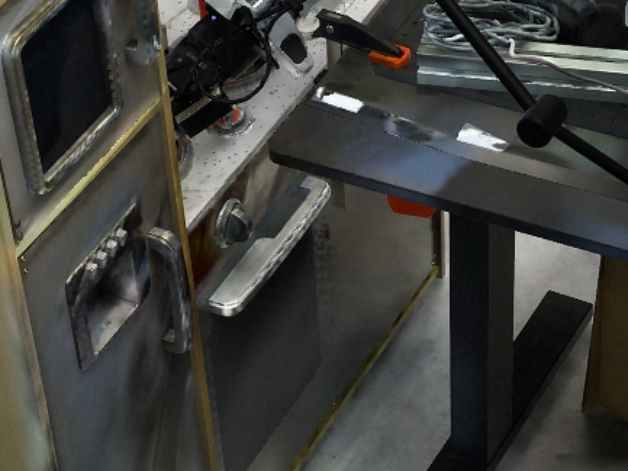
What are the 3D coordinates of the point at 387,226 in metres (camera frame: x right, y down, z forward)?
(0.097, -0.011, 2.747)

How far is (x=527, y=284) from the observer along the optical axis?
2947 mm

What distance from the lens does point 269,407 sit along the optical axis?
2.554m

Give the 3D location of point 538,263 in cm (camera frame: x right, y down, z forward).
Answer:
(32.0, 3.9, 298.0)

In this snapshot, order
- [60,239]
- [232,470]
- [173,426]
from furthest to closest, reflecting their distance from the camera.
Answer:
[232,470] > [173,426] > [60,239]

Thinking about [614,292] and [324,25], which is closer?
[324,25]

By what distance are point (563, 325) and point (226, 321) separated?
2.033 ft

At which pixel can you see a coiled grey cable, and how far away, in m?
(508,31), 2.089 m

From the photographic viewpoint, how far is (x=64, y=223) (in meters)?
1.989

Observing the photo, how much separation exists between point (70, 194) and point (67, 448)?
0.290m

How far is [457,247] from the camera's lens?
95.22 inches

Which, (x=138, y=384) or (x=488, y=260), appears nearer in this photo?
(x=138, y=384)

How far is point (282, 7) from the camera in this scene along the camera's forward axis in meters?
2.193

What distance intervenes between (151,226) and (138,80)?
0.182 metres

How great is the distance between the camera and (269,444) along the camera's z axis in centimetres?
258.4

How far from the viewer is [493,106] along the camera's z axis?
2.113 metres

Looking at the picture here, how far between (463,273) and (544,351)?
381 millimetres

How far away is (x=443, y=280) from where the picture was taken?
9.725 feet

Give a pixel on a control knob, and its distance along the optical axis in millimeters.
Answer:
(232, 234), 2295 millimeters
